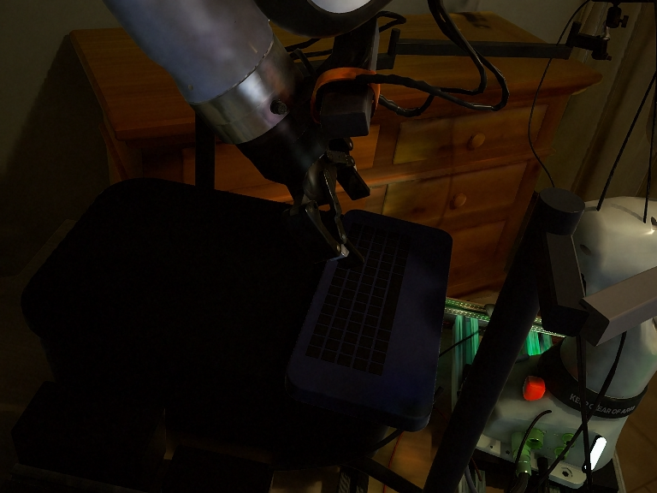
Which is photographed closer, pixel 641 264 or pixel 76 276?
pixel 641 264

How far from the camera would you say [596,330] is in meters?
0.377

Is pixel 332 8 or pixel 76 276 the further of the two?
pixel 76 276

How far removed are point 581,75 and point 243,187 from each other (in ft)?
3.328

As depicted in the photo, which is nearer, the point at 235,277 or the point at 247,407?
the point at 247,407

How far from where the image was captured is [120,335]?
765 millimetres

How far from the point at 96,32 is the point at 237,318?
1.131 meters

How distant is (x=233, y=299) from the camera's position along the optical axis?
0.838m

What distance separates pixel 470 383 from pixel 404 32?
1.557 metres

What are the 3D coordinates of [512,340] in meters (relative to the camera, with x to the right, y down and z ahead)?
(0.144, 0.073, 0.498)

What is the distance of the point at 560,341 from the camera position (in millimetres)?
854

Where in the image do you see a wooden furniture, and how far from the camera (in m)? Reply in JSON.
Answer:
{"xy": [433, 189], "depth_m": 1.848}

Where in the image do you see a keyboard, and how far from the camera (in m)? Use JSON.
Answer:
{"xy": [389, 323], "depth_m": 0.805}

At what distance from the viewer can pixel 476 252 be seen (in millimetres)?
2141

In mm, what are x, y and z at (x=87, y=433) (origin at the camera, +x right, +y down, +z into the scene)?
(-286, 222, 759)

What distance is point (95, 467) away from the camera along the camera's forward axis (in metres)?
0.764

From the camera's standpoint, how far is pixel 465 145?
5.900 feet

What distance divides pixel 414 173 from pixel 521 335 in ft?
4.290

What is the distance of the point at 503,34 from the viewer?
6.564 ft
